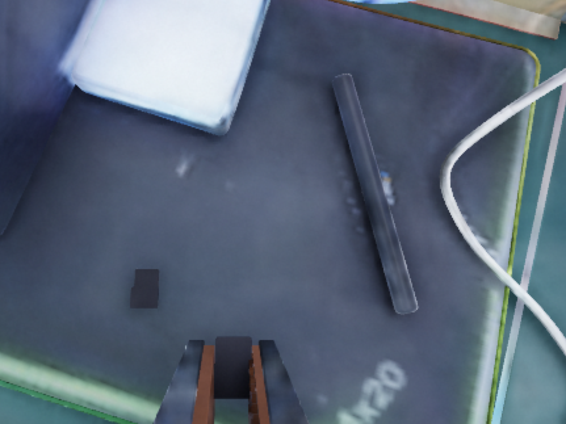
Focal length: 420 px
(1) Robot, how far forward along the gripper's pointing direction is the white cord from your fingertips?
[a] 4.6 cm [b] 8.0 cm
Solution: [a] 4.6 cm
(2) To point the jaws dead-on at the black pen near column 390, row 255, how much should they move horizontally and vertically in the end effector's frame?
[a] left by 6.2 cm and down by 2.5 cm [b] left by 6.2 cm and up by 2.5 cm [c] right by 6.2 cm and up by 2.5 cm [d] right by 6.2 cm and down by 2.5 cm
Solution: [c] right by 6.2 cm and up by 2.5 cm
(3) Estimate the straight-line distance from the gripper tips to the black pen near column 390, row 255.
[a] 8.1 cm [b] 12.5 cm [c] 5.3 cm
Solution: [a] 8.1 cm
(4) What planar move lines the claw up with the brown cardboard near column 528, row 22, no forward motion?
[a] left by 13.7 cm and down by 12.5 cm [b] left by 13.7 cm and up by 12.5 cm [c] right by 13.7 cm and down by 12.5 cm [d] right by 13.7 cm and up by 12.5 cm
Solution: [d] right by 13.7 cm and up by 12.5 cm
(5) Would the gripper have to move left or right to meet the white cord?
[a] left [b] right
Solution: [b] right
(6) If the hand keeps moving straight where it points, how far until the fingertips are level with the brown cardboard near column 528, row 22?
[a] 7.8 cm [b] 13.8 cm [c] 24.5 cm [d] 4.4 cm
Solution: [a] 7.8 cm
